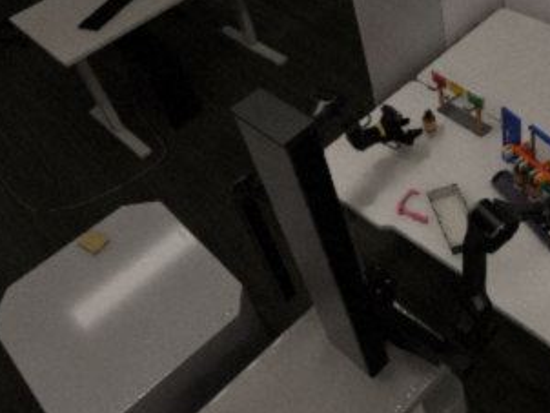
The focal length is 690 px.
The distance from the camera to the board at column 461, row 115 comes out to 237 cm.
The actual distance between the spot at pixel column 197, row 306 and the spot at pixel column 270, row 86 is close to 190 cm.
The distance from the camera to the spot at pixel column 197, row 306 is 246 cm.
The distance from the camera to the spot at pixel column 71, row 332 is 254 cm.
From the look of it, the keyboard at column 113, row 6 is 352 cm from the camera.
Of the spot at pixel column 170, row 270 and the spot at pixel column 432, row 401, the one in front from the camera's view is the spot at pixel column 432, row 401.
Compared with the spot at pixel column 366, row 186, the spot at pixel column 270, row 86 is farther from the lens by 175 cm.
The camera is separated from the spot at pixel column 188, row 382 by 240 cm.
